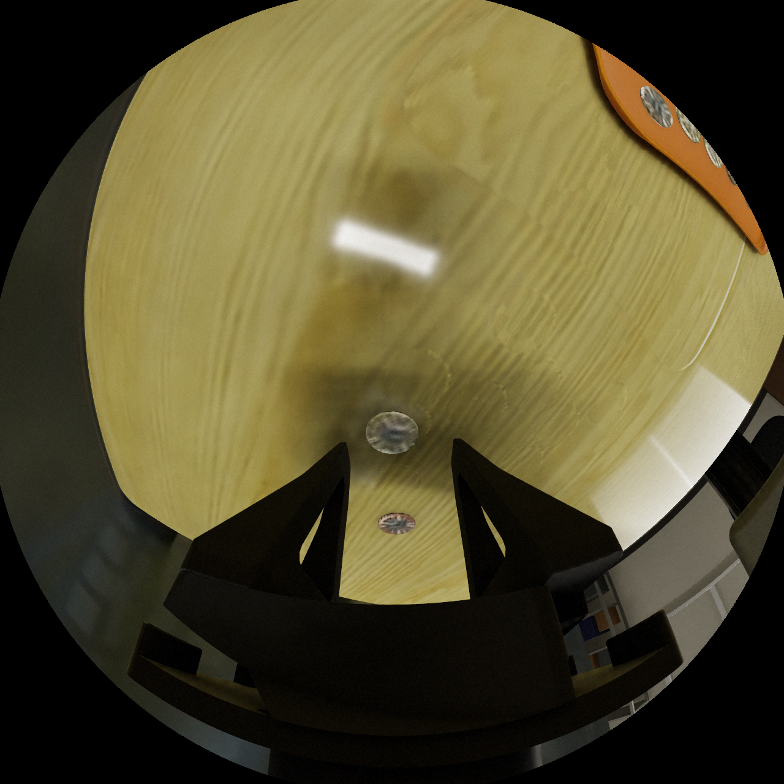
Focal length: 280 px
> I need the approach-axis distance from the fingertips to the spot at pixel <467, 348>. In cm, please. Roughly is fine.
It's 2 cm.
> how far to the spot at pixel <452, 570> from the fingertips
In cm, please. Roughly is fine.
My estimate: 18 cm.
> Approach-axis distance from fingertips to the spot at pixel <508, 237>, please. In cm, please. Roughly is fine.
Approximately 2 cm.
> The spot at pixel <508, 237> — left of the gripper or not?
no
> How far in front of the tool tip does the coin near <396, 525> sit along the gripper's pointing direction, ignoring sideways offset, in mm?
17 mm in the pointing direction.
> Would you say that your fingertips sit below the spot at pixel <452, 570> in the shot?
No.
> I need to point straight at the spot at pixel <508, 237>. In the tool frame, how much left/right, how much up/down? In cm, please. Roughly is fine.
Go 4 cm to the right and 9 cm up.
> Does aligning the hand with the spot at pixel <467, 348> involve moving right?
yes
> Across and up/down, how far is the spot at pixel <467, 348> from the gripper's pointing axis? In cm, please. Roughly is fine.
To center the spot at pixel <467, 348> on the tool axis, the gripper moves 3 cm to the right and 4 cm up.
